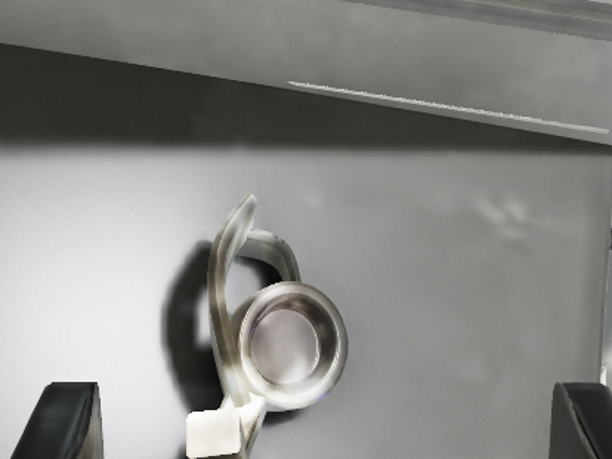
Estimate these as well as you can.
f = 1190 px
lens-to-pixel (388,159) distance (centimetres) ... 23.5
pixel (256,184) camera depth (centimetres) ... 23.1
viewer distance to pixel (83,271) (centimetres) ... 22.1
